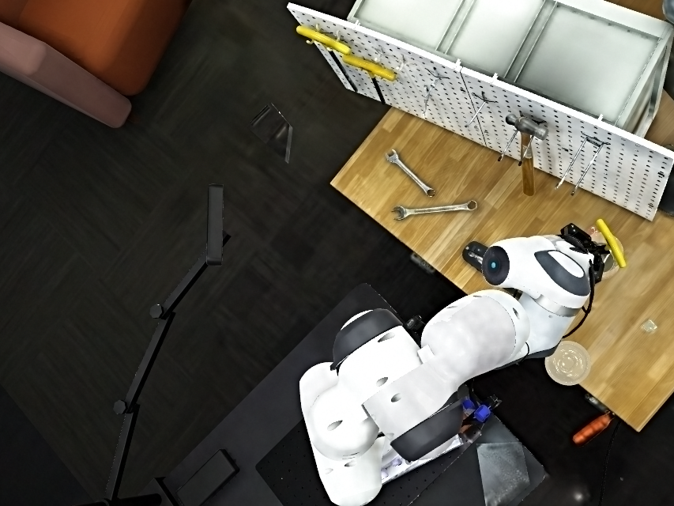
Input: dist the hammer at <523, 126> to the round dish at <577, 364>?
Output: about 0.54 meters
Input: dist the spot at <564, 323> to the spot at <506, 440>?
Output: about 0.45 meters
Input: dist the spot at <252, 79> to the spot at <274, 221>?
Output: about 0.60 meters
